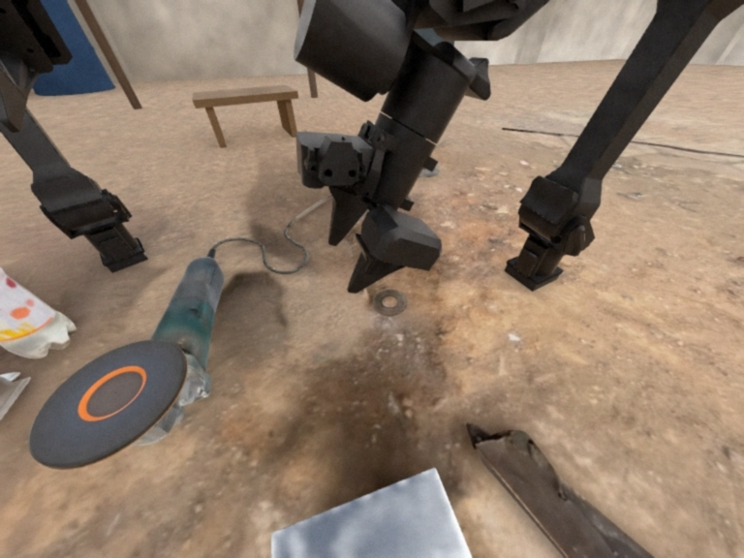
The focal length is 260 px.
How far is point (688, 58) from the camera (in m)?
0.253
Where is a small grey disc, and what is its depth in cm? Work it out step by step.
Position in the image: (379, 295)
Opposite edges: (373, 302), (406, 302)
Size in the image = 406 − 373 = 33 px
Real size ≈ 5.4 cm
Depth = focal length × real size ÷ size in the image = 260 × 5.4 ÷ 33 = 42.5 cm
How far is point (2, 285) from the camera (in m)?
0.305
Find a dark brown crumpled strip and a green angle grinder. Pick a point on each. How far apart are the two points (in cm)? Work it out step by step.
Dark brown crumpled strip: at (562, 511), depth ≈ 22.5 cm
Green angle grinder: at (81, 423), depth ≈ 20.5 cm
Difference across the image ≈ 40.3 cm
Depth difference = 22.5 − 20.5 = 2.0 cm
Distance = √(difference across the image² + depth difference²) = √(40.3² + 2.0²) = 40.3 cm
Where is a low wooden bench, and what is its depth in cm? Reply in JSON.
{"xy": [221, 98], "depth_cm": 95.3}
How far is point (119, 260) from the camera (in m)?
0.483
